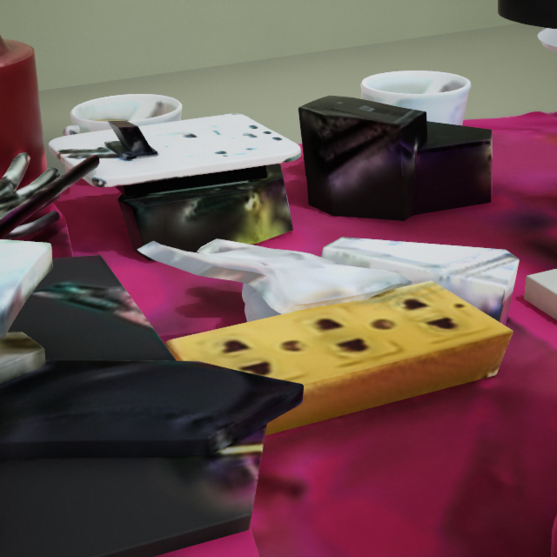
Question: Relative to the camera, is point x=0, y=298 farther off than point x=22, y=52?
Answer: no

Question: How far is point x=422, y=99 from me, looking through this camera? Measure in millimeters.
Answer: 577 millimetres

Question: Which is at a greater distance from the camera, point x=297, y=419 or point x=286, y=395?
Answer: point x=297, y=419

